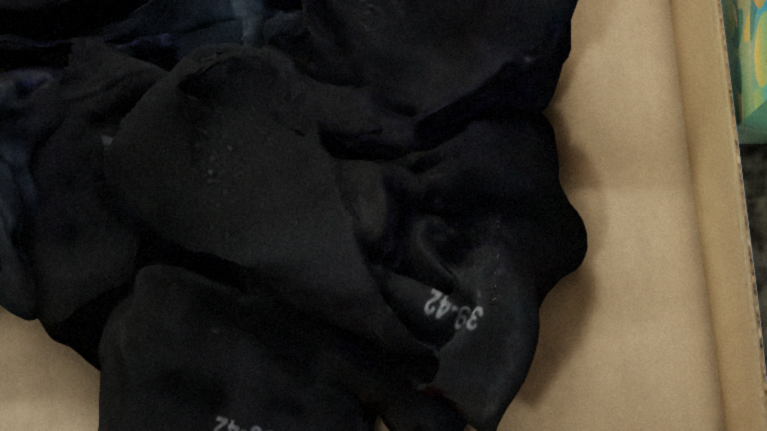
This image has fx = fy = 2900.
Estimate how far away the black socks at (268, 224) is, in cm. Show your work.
Actual size: about 14.1 cm
Opposite edges: (105, 152), (494, 324)
Apparent size = sqrt((494 - 105)^2 + (324 - 152)^2) = 425 px
Distance from the camera = focal length * actual size / apparent size = 2900 * 14.1 / 425 = 96.2 cm
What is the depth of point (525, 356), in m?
0.952
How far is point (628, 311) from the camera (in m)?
1.004
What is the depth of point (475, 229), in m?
0.981
